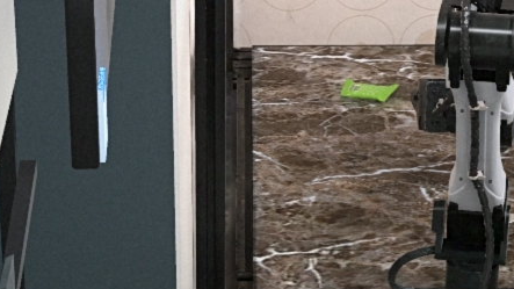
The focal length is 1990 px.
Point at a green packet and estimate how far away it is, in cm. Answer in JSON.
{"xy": [360, 93], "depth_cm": 286.6}
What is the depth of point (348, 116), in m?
2.822
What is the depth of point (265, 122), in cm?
280.6
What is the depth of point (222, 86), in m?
1.929
